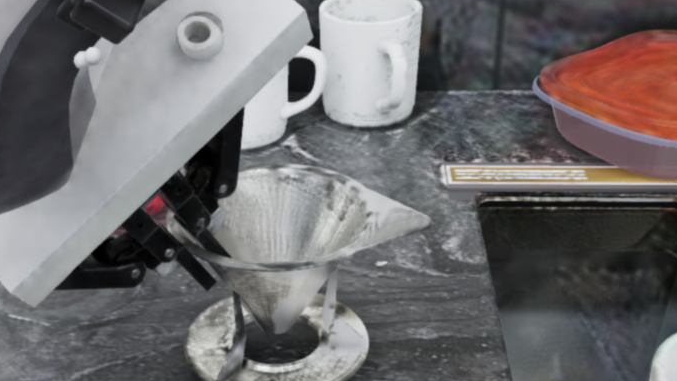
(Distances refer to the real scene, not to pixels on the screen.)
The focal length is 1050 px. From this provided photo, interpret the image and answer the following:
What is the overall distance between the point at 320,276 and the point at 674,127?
0.326 meters

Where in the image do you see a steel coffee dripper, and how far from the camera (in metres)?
(274,271), 0.491 metres

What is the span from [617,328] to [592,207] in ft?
0.641

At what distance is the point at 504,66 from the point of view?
0.917 m

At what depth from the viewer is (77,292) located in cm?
64.8

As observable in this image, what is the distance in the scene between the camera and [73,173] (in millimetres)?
338

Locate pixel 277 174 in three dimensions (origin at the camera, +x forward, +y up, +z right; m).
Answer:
(0.579, 0.009, -0.034)

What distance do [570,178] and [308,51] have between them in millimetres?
213

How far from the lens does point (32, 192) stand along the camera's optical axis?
238mm

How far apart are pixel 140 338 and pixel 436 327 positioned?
17.3cm

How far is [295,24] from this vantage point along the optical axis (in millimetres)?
350

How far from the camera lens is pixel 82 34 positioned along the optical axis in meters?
0.188

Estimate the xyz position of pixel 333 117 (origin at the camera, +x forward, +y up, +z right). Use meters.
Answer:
(0.869, 0.059, -0.005)

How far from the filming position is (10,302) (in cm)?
63.7

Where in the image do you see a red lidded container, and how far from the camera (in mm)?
(637, 158), 771 mm

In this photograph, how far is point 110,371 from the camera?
1.896 ft

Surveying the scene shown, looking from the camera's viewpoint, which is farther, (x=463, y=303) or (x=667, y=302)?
(x=667, y=302)

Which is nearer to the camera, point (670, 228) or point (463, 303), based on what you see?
point (463, 303)
